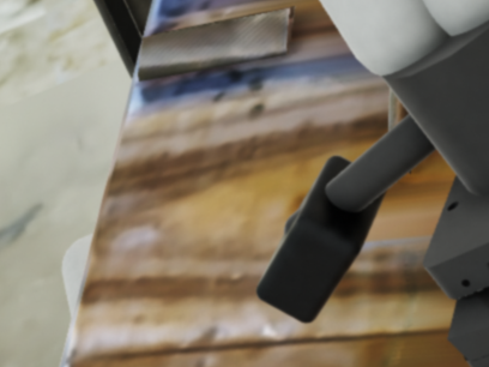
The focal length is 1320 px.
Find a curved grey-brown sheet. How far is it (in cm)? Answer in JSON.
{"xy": [246, 32], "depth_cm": 74.0}
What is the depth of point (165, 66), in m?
0.75
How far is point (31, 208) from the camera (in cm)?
191.0
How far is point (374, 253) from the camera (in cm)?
61.9
